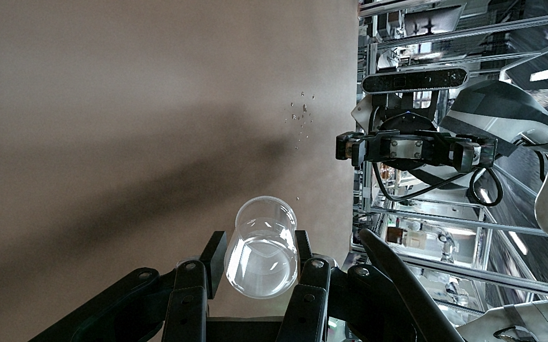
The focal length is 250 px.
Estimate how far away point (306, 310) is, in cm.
7.9
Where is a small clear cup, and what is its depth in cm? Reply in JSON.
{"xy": [266, 263], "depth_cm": 13.9}
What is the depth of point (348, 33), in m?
0.992
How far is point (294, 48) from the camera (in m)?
0.578
